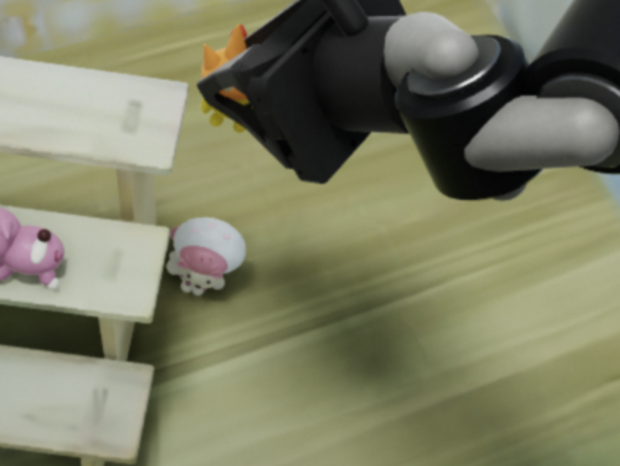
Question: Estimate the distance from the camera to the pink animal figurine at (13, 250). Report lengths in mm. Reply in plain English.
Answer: The depth is 646 mm.

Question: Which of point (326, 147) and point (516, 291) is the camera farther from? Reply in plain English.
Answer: Point (516, 291), I'd say.

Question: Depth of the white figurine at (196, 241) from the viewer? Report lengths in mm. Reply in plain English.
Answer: I'd say 759 mm.

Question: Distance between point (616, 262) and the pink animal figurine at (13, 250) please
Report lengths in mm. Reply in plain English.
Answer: roughly 437 mm

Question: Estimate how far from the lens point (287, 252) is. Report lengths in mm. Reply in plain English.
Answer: That's 812 mm.

